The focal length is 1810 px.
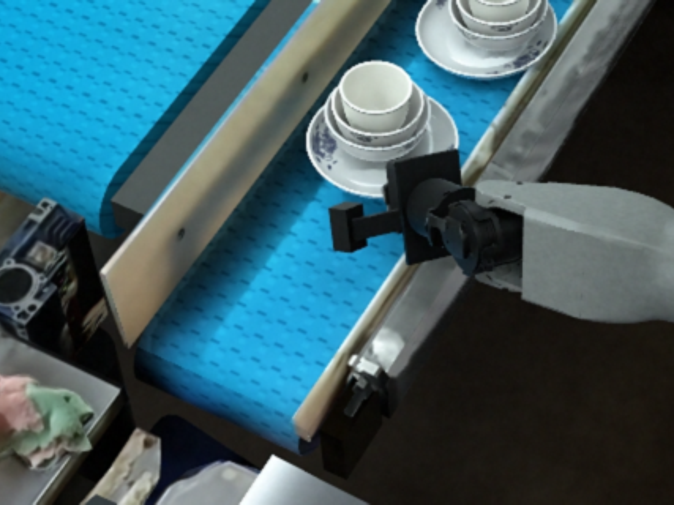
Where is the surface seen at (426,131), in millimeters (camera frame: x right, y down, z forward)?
(93, -125, 1878)

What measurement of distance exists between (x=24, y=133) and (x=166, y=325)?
35.1 cm

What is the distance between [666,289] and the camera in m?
1.515

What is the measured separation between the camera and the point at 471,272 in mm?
1608

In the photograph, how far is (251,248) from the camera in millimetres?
1864

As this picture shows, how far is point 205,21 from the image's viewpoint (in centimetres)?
212.0

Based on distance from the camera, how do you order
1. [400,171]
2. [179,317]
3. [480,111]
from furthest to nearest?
1. [480,111]
2. [179,317]
3. [400,171]

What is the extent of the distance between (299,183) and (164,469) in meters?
0.353

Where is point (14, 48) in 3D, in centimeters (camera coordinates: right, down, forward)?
(-37.7, -23.9, 210.9)

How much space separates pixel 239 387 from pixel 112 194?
0.336 m

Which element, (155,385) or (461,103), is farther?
(461,103)

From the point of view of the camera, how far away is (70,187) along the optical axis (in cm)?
199.7

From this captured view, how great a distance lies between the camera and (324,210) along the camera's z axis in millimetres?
1890

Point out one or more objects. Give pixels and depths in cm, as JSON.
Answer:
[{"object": "pink-green crumpled cloth", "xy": [65, 417], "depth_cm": 173.5}]

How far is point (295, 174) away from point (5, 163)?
346 mm

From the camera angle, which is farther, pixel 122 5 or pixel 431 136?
pixel 122 5

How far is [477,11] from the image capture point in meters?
1.963

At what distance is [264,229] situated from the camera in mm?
1879
